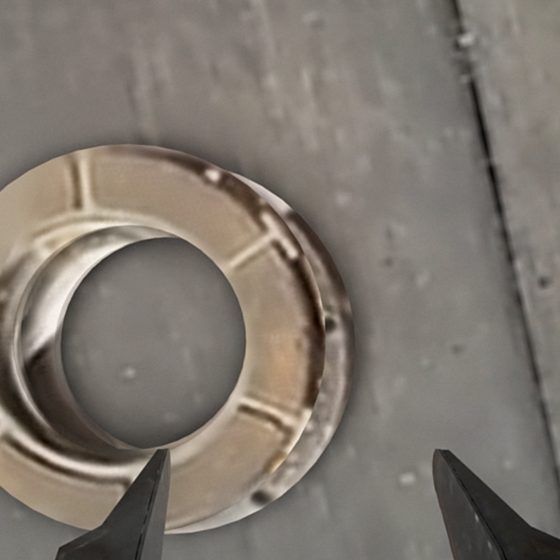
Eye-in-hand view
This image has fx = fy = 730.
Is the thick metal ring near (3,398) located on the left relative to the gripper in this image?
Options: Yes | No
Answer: Yes
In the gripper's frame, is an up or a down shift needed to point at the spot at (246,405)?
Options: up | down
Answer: down
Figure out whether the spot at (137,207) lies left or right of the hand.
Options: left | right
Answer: left
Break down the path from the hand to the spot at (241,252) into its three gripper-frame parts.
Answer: Left by 0.012 m, then up by 0.018 m, then forward by 0.062 m
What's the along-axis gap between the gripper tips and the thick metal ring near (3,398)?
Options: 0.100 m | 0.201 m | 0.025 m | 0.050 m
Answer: 0.050 m
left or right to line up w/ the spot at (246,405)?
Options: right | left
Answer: left
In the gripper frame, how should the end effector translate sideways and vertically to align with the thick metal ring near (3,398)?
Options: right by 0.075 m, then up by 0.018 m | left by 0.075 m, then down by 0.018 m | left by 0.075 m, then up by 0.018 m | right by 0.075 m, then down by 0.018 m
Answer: left by 0.075 m, then down by 0.018 m
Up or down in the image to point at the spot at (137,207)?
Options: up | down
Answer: up
